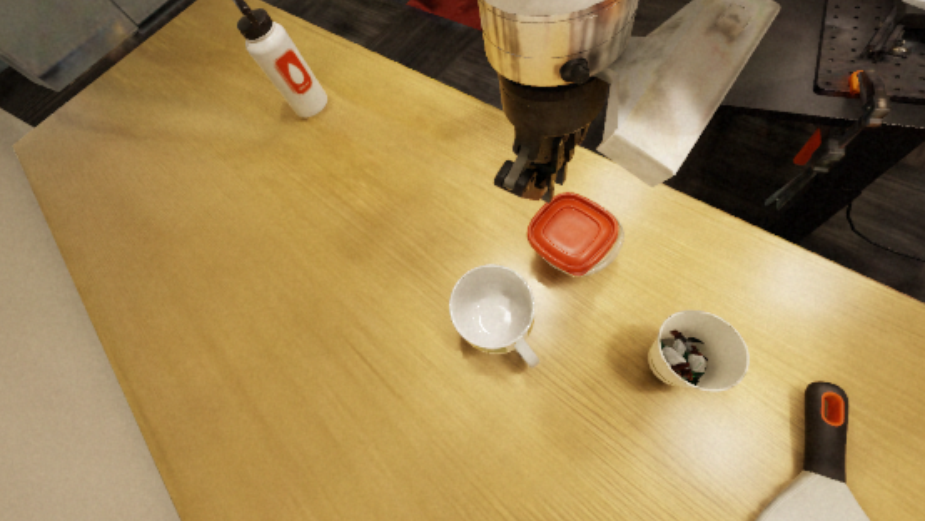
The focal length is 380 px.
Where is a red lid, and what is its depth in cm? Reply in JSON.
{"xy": [590, 236], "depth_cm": 54.8}
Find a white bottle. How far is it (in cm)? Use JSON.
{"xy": [284, 72], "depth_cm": 83.3}
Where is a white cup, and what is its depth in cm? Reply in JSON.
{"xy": [728, 373], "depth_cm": 43.8}
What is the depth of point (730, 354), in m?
0.45
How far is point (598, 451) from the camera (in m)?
0.50
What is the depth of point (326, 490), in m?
0.56
